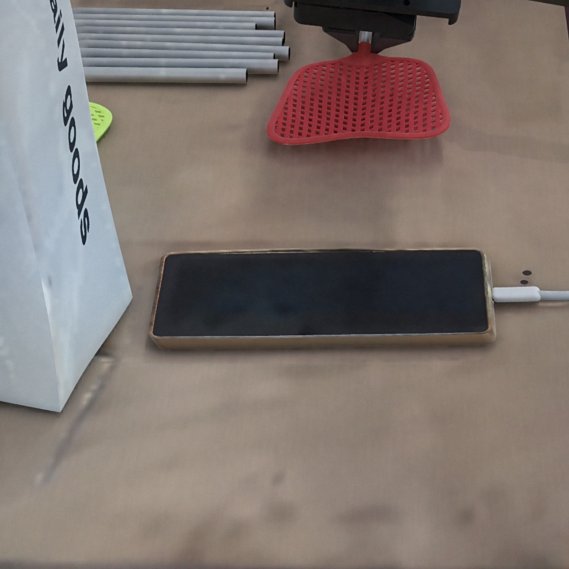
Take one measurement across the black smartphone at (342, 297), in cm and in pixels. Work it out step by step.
Real size ≈ 17.2 cm
Endpoints: (153, 300), (491, 295)
Size in pixels = √((491 − 153)² + (300 − 295)²) = 338 px
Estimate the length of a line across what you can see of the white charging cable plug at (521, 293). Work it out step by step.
Real size ≈ 2.5 cm
Endpoints: (491, 295), (539, 293)
Size in pixels = √((539 − 491)² + (295 − 293)²) = 48 px
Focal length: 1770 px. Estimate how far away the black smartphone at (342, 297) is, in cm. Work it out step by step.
Distance = focal length × real size / size in pixels = 1770 × 17.2 / 338 = 90.1 cm
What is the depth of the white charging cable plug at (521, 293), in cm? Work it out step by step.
Distance = focal length × real size / size in pixels = 1770 × 2.5 / 48 = 92.2 cm
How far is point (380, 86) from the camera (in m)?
1.067
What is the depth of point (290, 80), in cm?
107.9
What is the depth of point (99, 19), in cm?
117.4
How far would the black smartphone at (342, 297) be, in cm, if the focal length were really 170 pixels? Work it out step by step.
Distance = focal length × real size / size in pixels = 170 × 17.2 / 338 = 8.7 cm
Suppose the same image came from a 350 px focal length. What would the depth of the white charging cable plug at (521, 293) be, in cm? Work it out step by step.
Distance = focal length × real size / size in pixels = 350 × 2.5 / 48 = 18.2 cm
